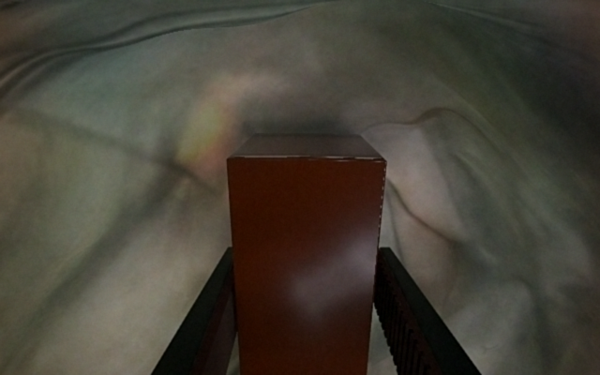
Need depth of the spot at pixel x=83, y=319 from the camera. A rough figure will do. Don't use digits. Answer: fifteen centimetres
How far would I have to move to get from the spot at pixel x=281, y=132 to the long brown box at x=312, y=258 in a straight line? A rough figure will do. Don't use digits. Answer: seven centimetres
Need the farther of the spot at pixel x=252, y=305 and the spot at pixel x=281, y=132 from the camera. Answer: the spot at pixel x=281, y=132
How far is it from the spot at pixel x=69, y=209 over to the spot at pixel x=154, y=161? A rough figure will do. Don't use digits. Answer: three centimetres
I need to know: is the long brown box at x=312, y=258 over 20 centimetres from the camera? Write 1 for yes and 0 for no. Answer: 0
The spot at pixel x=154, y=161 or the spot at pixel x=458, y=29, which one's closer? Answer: the spot at pixel x=458, y=29
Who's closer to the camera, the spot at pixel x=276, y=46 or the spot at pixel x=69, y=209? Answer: the spot at pixel x=69, y=209
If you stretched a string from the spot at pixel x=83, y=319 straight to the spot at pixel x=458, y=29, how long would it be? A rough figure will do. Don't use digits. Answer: nineteen centimetres
